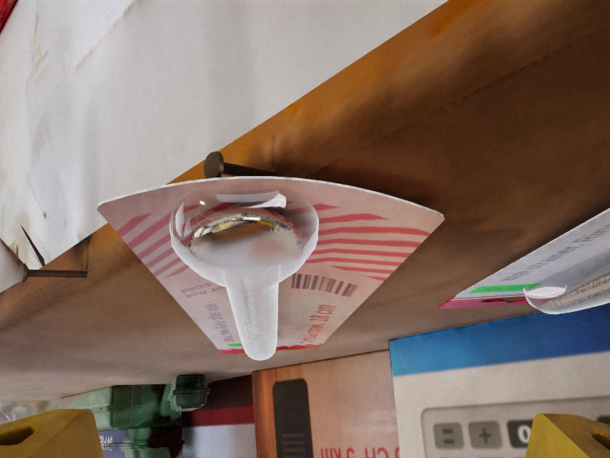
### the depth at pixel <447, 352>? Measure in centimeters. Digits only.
28.4

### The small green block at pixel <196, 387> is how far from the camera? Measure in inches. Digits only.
17.4

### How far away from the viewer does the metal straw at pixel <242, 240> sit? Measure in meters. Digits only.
0.097

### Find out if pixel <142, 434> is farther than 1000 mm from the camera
No.

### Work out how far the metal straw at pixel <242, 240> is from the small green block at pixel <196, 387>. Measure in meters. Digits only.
0.371

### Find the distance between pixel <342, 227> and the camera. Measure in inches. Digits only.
4.4

